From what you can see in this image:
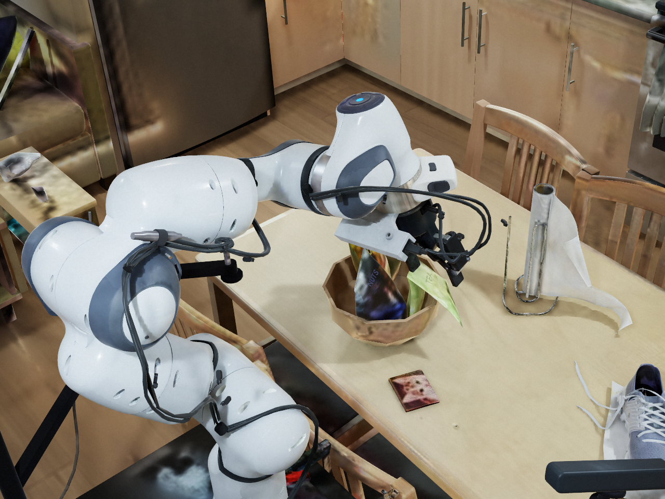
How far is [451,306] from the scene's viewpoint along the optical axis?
1963 millimetres

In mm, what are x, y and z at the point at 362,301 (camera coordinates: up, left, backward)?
(-104, -61, -1903)

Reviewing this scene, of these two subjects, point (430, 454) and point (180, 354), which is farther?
point (430, 454)

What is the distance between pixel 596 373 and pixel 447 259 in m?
0.80

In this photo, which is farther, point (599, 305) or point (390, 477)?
point (599, 305)

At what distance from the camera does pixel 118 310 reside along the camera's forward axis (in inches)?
39.10

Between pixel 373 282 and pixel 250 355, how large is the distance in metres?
0.30

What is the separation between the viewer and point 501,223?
239.5cm

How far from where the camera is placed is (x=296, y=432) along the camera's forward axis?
1.24 m

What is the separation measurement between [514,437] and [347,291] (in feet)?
1.67

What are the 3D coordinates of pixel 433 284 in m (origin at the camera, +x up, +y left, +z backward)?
(-0.072, -0.209, -1.975)

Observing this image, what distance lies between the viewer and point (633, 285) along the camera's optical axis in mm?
2182

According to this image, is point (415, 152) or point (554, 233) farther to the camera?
point (415, 152)

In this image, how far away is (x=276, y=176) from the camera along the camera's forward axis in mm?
1337

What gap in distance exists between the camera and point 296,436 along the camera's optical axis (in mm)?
1244

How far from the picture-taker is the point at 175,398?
1.16 meters

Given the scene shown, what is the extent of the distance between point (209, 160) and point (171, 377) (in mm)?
264
